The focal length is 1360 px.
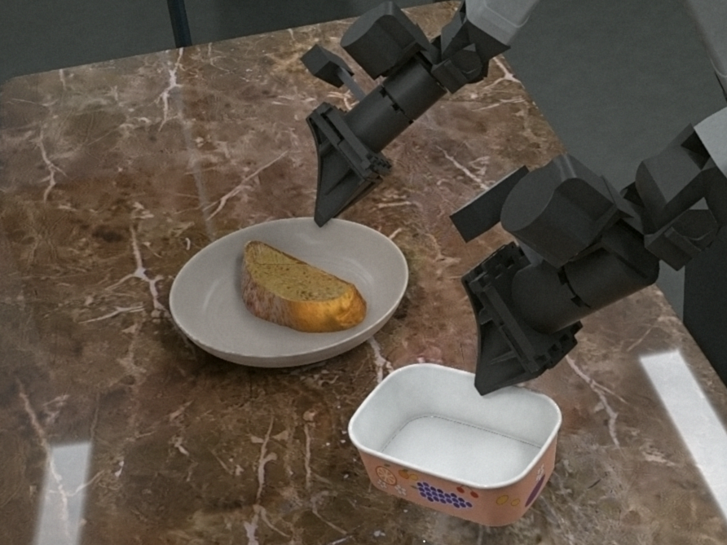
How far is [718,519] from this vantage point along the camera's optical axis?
1131 mm

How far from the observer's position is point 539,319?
1065mm

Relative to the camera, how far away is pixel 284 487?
1216 mm

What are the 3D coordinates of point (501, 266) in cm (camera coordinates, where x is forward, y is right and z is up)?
(108.0, 11.0, 0.5)

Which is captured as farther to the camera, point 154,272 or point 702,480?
point 154,272

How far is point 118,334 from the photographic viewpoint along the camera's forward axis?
1436 mm

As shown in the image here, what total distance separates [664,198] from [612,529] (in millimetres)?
310

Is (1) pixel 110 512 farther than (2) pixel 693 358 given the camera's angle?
No

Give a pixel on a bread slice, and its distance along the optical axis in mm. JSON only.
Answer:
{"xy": [279, 283], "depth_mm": 1416}

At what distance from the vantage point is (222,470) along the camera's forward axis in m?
1.24

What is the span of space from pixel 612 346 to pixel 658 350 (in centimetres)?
4.5

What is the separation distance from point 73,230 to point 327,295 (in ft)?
1.29

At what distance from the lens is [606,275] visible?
1.01m

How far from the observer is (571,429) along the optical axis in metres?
1.24

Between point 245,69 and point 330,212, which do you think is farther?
point 245,69

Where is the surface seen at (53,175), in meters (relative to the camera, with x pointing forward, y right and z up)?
(1.737, -0.397, 0.124)

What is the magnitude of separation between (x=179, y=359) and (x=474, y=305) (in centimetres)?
40.7

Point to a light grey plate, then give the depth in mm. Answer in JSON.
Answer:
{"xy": [225, 331], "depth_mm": 1410}

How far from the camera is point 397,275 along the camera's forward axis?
1.43 meters
